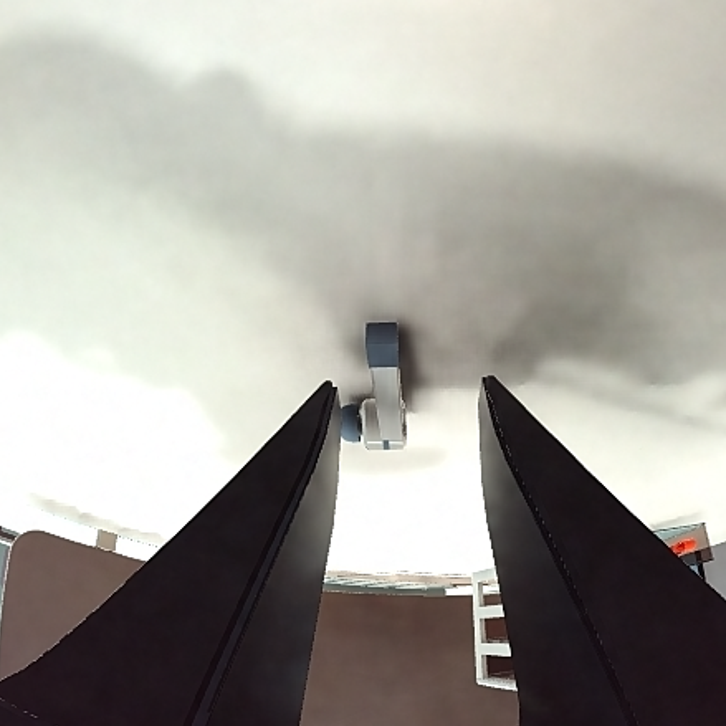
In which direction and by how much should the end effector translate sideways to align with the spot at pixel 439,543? right: 28 mm
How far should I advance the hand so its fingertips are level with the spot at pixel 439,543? 72 mm
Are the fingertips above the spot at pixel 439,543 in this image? yes
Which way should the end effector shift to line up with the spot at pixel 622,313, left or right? right
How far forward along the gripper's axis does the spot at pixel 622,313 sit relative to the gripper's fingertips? 7 mm
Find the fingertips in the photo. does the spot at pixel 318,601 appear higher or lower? lower
